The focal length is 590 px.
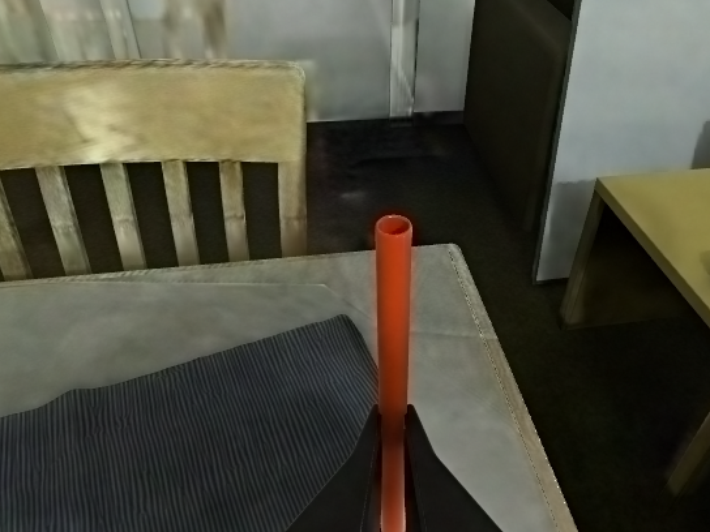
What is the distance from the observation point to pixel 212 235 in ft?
6.060

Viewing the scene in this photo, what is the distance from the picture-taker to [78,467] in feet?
1.333

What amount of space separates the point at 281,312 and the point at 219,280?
0.241 feet

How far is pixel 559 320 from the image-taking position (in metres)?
1.515

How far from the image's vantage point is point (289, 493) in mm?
390

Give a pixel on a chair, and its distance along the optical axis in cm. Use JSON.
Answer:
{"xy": [172, 97], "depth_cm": 61.0}

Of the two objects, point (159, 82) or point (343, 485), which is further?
point (159, 82)

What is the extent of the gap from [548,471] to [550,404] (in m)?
1.011

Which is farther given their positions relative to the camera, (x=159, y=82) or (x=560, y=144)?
(x=560, y=144)

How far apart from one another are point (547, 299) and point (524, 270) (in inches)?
5.05

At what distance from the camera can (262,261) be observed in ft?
1.885

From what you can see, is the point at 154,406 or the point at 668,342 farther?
the point at 668,342

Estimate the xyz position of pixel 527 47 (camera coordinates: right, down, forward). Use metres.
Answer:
(0.444, -0.560, 1.466)

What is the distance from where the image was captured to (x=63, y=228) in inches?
26.18

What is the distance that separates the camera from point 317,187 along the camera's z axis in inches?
80.78

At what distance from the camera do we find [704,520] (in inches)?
44.40

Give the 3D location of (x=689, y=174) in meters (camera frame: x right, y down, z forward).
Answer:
(0.742, -0.204, 1.255)

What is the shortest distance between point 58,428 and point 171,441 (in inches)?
3.18
